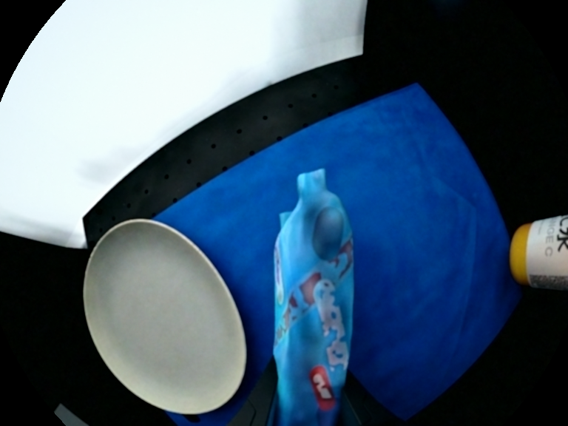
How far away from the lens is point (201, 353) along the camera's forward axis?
15.9 centimetres

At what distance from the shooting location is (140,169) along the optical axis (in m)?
0.199

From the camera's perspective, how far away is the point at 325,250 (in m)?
0.081

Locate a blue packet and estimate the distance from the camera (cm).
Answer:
(302,366), 6.9 cm

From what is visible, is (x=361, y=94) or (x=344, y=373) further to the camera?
(x=361, y=94)

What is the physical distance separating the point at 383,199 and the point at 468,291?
5.86 inches

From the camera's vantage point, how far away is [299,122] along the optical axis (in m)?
0.196

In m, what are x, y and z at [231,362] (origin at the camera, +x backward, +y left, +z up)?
(-0.151, 0.047, -0.133)

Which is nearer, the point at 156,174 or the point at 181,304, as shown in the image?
the point at 181,304

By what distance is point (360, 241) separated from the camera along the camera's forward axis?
17.2 cm

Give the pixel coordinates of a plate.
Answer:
(147,286)

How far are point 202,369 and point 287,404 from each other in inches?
5.60

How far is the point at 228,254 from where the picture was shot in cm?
17.6

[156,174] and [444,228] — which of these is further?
[156,174]

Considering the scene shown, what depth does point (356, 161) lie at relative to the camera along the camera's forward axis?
0.605 ft

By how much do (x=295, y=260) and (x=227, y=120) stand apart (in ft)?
0.591

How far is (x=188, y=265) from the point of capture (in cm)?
17.2

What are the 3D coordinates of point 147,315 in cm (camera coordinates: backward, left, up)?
(-16.7, 14.1, -10.6)

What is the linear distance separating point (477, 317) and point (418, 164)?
0.195m
